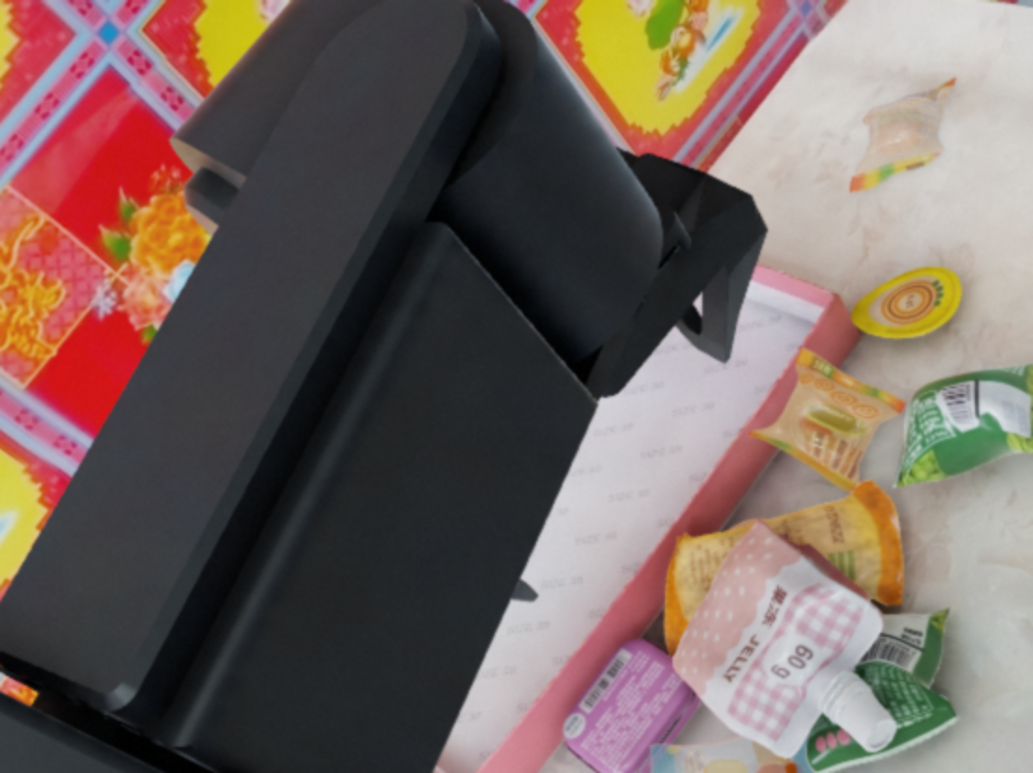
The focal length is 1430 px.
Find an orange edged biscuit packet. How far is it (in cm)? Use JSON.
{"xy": [873, 557], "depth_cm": 57.5}
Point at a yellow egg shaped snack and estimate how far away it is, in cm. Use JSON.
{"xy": [886, 312], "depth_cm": 65.4}
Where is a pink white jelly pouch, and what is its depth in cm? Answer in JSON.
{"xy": [802, 652], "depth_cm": 54.3}
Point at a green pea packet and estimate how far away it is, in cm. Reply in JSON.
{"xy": [936, 421], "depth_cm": 57.7}
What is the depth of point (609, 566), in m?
0.683
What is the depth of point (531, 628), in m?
0.690
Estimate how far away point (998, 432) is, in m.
0.563
